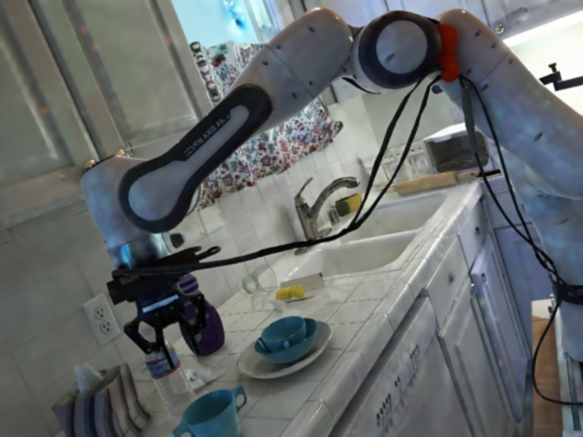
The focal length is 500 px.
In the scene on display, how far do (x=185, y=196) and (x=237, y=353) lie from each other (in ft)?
2.11

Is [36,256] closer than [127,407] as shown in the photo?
No

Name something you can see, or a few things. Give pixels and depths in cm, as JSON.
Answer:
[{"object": "striped tissue box", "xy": [104, 400], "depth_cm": 92.7}, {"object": "rolling pin", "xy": [430, 183], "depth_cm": 208.6}, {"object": "blue cup", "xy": [207, 413], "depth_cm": 89.1}, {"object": "base cabinet door", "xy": [502, 333], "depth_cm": 180.5}]

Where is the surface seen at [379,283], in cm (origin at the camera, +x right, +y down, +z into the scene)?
(23.2, 17.1, 131.1)

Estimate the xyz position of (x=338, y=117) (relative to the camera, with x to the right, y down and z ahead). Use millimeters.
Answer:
(232, -500, 2468)

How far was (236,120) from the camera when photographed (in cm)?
67.8

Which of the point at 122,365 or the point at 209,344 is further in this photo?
the point at 209,344

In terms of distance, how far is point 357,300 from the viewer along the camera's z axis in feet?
4.12

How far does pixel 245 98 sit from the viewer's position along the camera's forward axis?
2.223 feet

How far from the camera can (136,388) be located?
1.03m

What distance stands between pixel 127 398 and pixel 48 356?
0.870 feet

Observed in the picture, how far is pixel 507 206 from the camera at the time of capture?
1.95 m

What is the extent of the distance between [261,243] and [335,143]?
0.81 meters

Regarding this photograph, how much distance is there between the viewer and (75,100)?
95.3cm

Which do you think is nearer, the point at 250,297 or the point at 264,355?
the point at 264,355

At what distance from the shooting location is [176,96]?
1.16 metres

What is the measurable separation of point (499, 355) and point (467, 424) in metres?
0.42

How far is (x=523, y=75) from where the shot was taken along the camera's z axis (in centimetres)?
72.3
